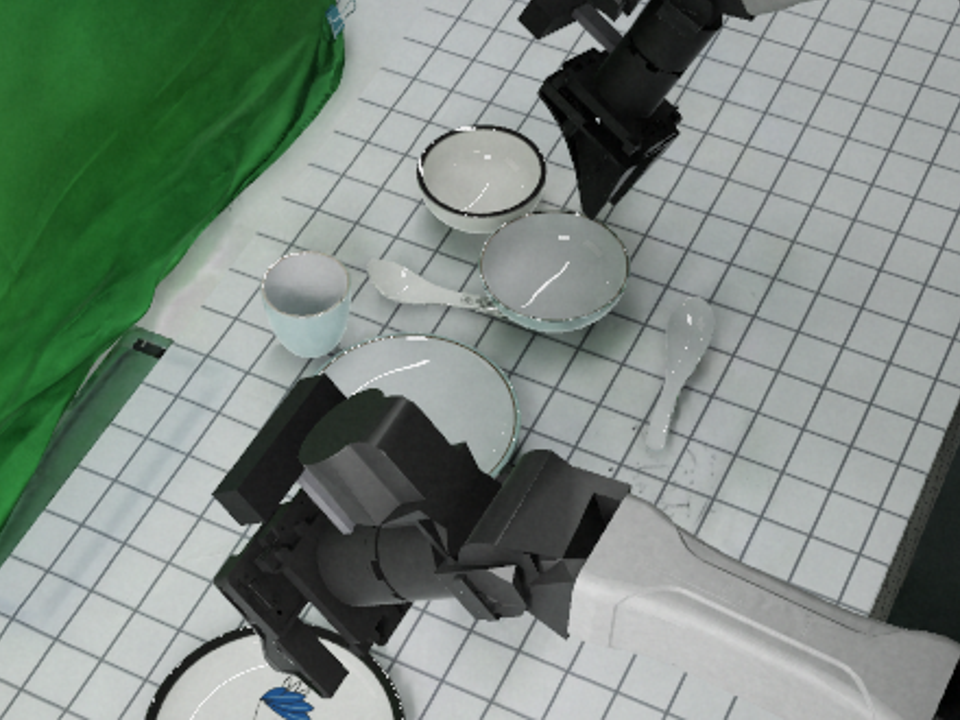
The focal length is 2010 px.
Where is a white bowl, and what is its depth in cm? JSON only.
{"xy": [470, 197], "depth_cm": 178.9}
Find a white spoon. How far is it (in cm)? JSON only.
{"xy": [684, 354], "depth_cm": 166.4}
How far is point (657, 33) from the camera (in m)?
1.576
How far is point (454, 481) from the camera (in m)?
1.045
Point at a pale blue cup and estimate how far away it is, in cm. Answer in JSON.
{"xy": [293, 293], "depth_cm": 168.6}
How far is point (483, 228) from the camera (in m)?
1.724
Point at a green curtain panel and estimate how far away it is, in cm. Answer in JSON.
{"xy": [260, 55], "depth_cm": 176.5}
